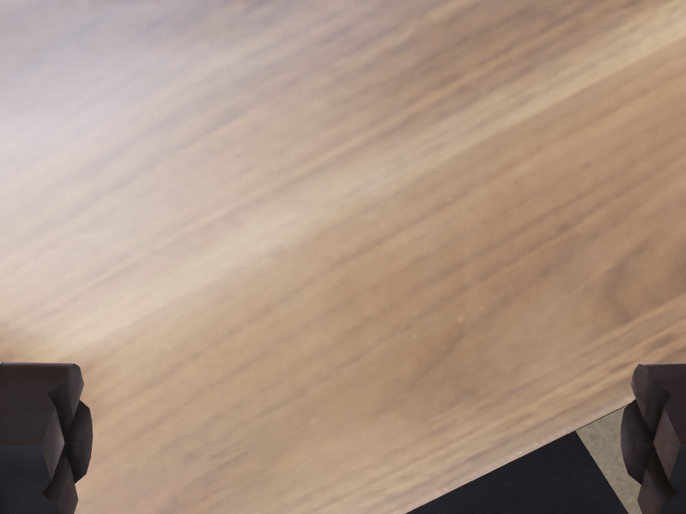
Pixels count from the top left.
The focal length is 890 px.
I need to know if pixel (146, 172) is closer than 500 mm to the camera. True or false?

True

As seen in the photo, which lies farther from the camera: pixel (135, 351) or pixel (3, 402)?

Of pixel (135, 351) and pixel (3, 402), the more distant from the viewpoint is pixel (135, 351).

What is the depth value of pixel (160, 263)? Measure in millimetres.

From where the picture was taken, pixel (160, 263) is about 228 mm away.

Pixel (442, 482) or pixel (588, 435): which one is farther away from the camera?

Ranking pixel (442, 482) and pixel (588, 435) by depth, the farther comes out as pixel (588, 435).

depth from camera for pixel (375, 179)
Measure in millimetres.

Measured from the camera, pixel (375, 179) is 228 mm away.

